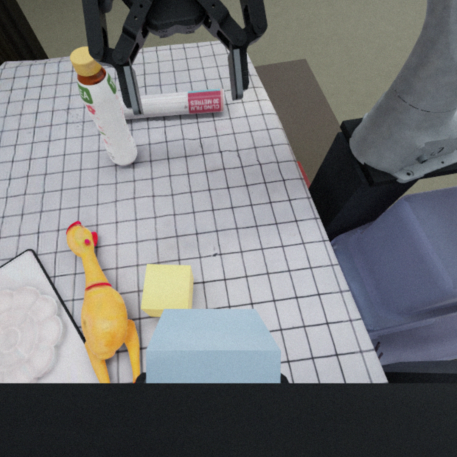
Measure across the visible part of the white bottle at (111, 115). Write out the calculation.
Physical size ≈ 5.5 cm
Edge pixels: (94, 122), (123, 112)
Size in pixels = √((123 − 94)² + (122 − 112)²) = 31 px
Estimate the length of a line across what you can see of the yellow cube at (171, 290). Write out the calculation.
Physical size ≈ 8.5 cm
Edge pixels: (143, 289), (193, 292)
Size in pixels = √((193 − 143)² + (292 − 289)²) = 50 px
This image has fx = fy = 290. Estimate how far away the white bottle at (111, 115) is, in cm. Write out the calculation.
Distance = focal length × physical size / size in pixels = 290 × 5.5 / 31 = 51.5 cm
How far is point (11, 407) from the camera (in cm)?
3.5
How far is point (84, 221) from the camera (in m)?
0.575
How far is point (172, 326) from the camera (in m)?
0.182
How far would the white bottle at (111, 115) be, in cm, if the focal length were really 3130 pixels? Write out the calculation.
Distance = focal length × physical size / size in pixels = 3130 × 5.5 / 31 = 555.3 cm
